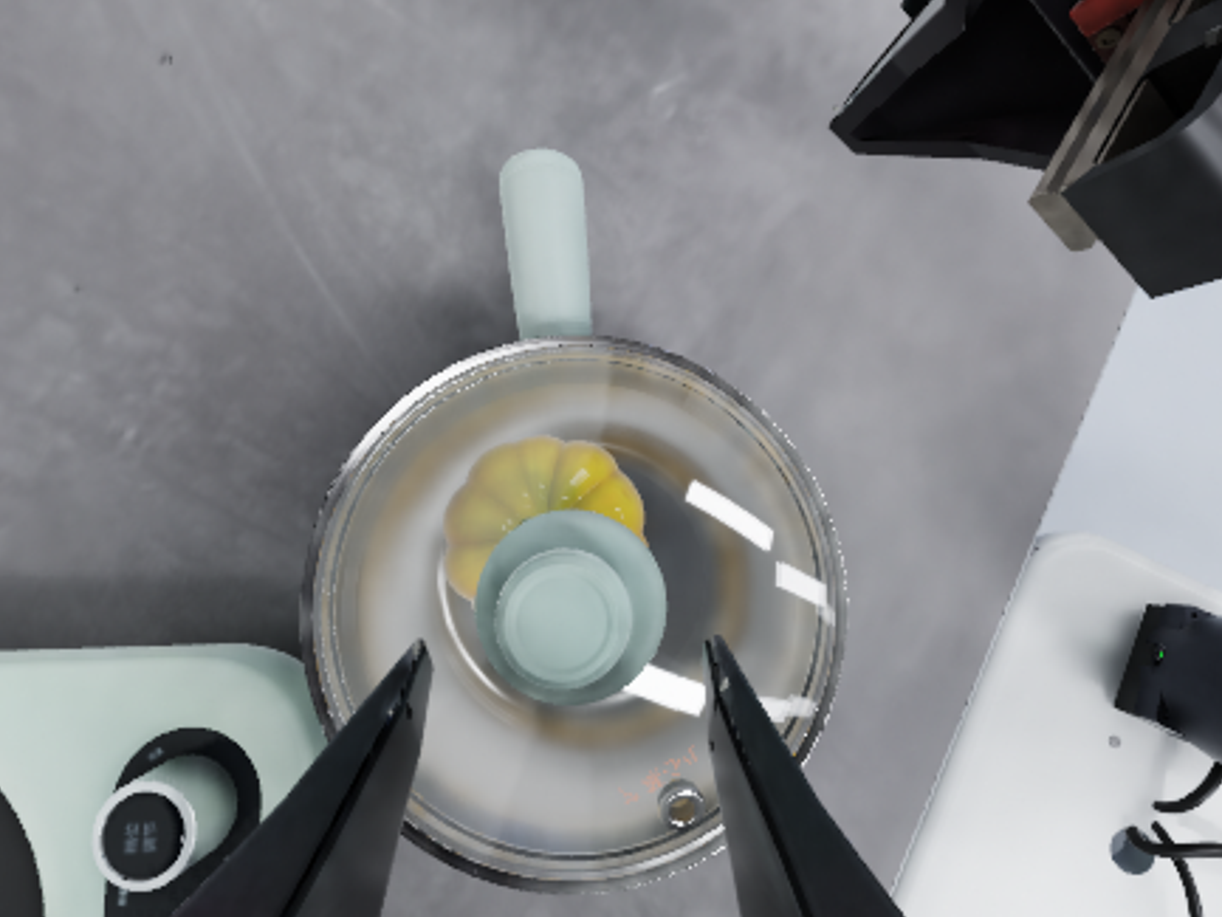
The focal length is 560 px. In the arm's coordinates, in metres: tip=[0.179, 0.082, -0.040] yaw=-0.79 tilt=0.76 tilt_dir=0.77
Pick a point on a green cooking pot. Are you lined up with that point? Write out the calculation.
Green cooking pot: pixel (537, 258)
Going straight down, the gripper lands at: (576, 637)
Offset right in the picture ≈ -0.017 m
Offset up in the picture ≈ 0.124 m
Picture right, in the arm's axes = (cos(yaw), sin(yaw)) = (cos(-0.79), sin(-0.79)) = (0.704, -0.710)
Picture up, in the arm's axes = (-sin(yaw), cos(yaw)) = (0.710, 0.704)
Move = offset right × picture right + offset up × picture up = -0.017 × (0.704, -0.710) + 0.124 × (0.710, 0.704) = (0.076, 0.099) m
Target = tip + move = (0.179, 0.082) + (0.076, 0.099) = (0.255, 0.181) m
Distance to move = √(0.076² + 0.099²) = 0.125 m
Lined up (within 0.02 m)? 0.125 ≥ 0.02, so no
